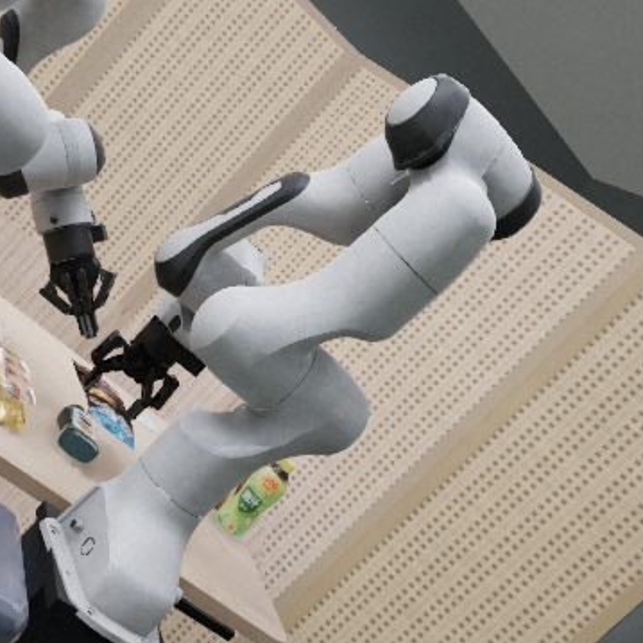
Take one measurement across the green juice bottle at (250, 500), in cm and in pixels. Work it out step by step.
True size: about 15.7 cm
Edges: (223, 528), (282, 469)
Apparent size = sqrt((282 - 223)^2 + (528 - 469)^2) = 83 px
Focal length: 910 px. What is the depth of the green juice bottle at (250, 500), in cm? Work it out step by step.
Distance from the camera = focal length * true size / apparent size = 910 * 15.7 / 83 = 172.1 cm
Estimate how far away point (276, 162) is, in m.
2.46
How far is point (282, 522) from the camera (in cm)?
209.0
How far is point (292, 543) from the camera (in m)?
2.06
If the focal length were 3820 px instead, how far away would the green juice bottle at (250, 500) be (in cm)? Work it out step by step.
Distance from the camera = focal length * true size / apparent size = 3820 * 15.7 / 83 = 722.6 cm
